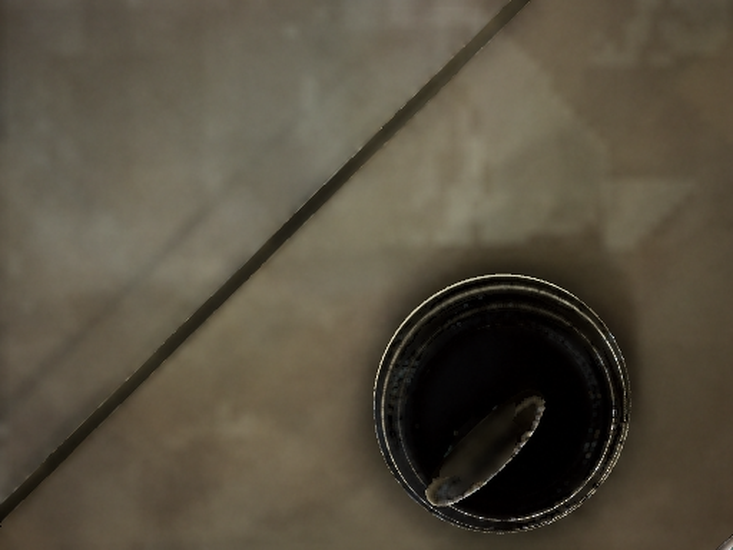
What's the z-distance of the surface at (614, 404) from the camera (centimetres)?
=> 20.8 cm.
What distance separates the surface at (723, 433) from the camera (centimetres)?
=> 21.7 cm.
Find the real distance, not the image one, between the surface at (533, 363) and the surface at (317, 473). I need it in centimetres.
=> 6.0 cm.
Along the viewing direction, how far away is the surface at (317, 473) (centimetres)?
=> 22.0 cm.
